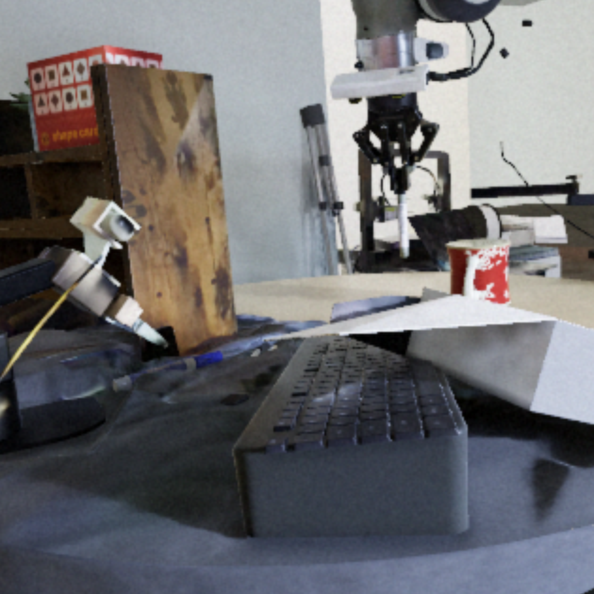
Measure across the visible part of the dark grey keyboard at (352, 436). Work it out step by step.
True span ≈ 13.8 cm
Edge pixels: (241, 436), (467, 436)
Span in pixels = 467 − 241 = 226 px
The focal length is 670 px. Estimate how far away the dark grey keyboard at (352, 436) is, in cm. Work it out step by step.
Distance = focal length × true span ÷ span in pixels = 670 × 13.8 ÷ 226 = 40.9 cm
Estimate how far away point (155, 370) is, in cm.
75.4
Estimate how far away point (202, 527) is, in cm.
42.9
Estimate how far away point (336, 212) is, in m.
2.533
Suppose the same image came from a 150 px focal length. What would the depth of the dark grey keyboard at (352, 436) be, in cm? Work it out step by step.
Distance = focal length × true span ÷ span in pixels = 150 × 13.8 ÷ 226 = 9.2 cm
